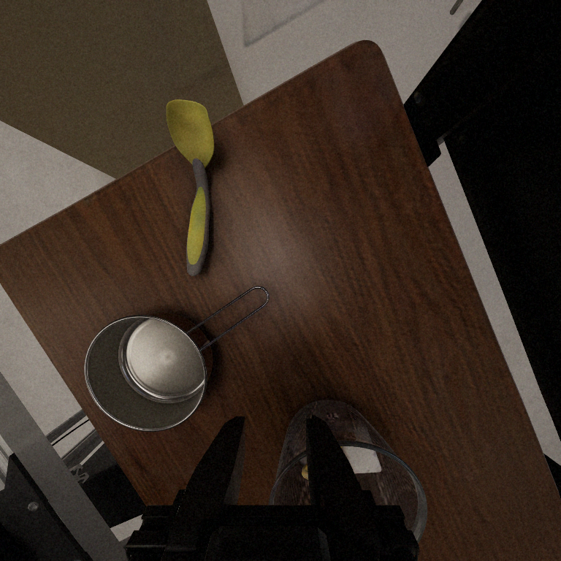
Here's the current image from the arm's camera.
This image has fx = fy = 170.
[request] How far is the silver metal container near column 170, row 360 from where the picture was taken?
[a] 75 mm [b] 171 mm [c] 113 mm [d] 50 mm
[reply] b
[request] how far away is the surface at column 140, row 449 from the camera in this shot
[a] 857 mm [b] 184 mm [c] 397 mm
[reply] b
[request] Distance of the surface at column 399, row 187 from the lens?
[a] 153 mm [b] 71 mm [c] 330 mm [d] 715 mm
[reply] a
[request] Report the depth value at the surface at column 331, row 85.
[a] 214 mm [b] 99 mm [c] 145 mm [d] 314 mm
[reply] c
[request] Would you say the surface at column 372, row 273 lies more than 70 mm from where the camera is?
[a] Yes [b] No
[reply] a
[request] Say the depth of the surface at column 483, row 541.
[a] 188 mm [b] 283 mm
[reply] a
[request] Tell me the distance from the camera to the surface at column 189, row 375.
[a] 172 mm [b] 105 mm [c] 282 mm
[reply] a
